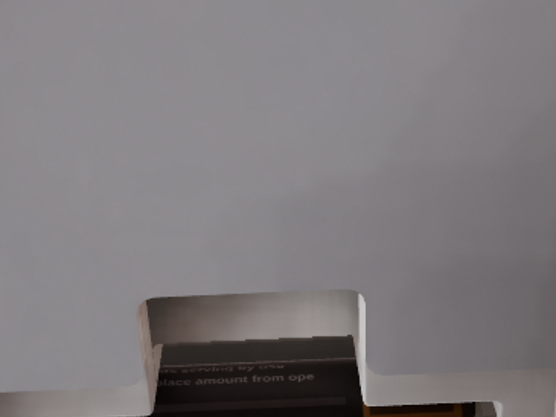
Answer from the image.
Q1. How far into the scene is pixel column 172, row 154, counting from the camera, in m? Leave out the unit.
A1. 0.081

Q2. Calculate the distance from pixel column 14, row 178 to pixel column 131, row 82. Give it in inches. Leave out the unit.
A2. 0.5

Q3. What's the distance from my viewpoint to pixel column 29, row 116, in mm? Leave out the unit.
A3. 79

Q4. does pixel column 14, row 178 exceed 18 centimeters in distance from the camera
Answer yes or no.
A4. No

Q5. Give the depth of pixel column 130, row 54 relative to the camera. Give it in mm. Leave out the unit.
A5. 77

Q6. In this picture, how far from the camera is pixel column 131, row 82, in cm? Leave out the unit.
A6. 7.8

